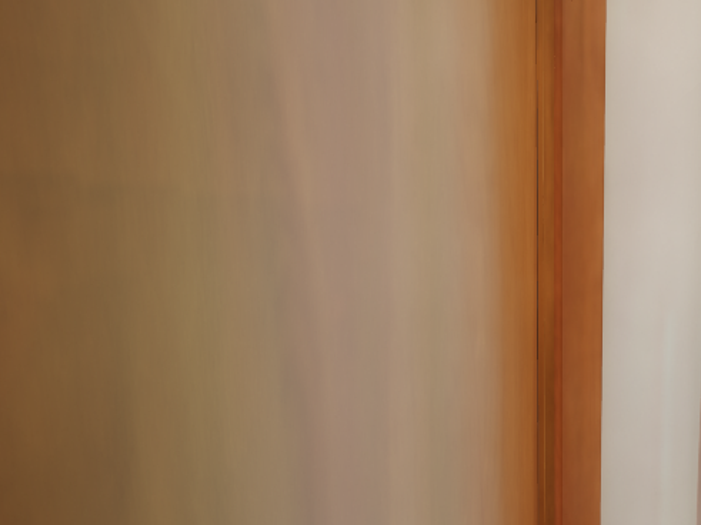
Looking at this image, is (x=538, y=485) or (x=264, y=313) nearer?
(x=264, y=313)

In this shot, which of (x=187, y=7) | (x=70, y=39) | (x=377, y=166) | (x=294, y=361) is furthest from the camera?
(x=377, y=166)

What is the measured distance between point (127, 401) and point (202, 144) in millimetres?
67

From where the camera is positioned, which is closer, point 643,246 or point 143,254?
point 143,254

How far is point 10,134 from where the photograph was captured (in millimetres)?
201

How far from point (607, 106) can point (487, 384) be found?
0.338 metres

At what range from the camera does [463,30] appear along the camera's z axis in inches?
24.35

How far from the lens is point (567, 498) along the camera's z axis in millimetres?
1051

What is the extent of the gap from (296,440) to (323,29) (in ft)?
0.412

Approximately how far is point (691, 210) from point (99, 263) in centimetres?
88.5

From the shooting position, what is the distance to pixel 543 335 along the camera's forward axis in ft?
3.317

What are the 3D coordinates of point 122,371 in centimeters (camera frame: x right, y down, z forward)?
(-4.6, 2.2, 24.4)

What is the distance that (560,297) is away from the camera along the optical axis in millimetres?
997

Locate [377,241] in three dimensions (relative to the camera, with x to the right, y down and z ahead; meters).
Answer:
(0.010, -0.008, 0.453)

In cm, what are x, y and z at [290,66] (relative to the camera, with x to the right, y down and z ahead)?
(-1.7, -5.6, 34.6)

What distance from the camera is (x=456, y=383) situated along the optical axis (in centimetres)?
62.7

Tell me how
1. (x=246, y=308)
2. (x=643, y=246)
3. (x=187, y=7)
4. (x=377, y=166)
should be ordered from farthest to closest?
(x=643, y=246) → (x=377, y=166) → (x=246, y=308) → (x=187, y=7)

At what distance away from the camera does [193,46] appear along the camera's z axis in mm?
276

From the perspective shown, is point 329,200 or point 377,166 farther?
point 377,166

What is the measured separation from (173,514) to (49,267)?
81 millimetres

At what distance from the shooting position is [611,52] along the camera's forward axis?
969mm

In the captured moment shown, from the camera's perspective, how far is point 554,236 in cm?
98.9

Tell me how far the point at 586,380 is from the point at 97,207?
0.833 metres
